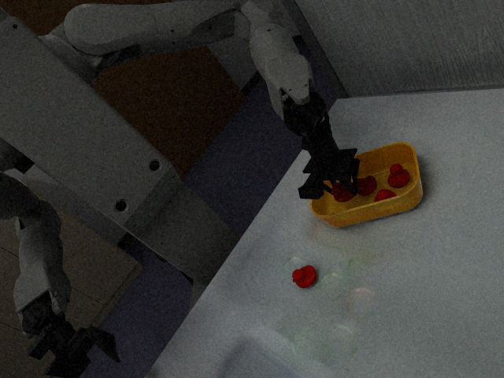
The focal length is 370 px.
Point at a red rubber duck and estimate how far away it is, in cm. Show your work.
Location: (305, 278)
Edges: (293, 281), (316, 272)
Span in the image = √((316 - 293)² + (281 - 272)²) = 25 px
Actual span ≈ 5.3 cm
Depth = focal length · actual span / span in the image = 370 · 5.3 / 25 = 78.4 cm
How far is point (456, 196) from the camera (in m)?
0.727
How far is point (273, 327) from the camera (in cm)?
78.1
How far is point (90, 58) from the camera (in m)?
0.836
